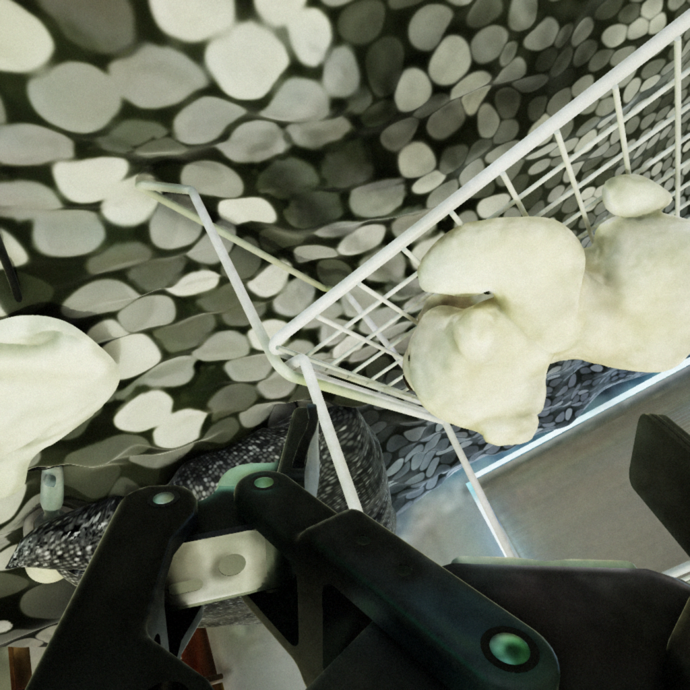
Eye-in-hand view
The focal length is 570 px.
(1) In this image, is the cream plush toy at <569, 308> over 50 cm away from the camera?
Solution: no
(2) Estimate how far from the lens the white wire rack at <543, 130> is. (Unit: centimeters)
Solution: 24.2 cm
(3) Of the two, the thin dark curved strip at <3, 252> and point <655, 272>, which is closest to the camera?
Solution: point <655, 272>
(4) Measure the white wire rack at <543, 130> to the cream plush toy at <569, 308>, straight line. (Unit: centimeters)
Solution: 8.2 cm
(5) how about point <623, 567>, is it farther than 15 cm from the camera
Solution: no
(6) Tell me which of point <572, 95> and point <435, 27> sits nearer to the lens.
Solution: point <435, 27>
